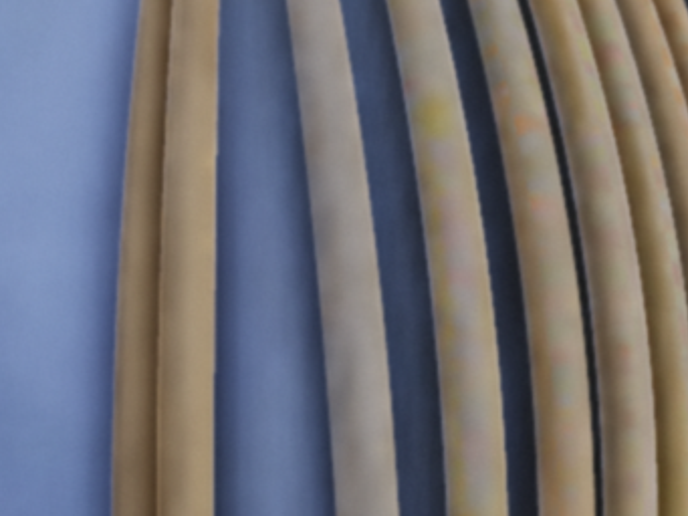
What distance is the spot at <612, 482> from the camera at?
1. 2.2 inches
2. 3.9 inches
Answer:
2
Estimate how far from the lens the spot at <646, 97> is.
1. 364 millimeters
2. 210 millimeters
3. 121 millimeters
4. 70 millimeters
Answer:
3
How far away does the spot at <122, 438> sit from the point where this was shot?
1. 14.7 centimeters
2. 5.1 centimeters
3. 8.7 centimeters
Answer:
3
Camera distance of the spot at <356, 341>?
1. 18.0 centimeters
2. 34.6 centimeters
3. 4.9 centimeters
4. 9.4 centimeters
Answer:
4
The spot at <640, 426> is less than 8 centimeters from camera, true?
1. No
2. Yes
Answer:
1
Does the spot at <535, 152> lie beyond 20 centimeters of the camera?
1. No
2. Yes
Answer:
1
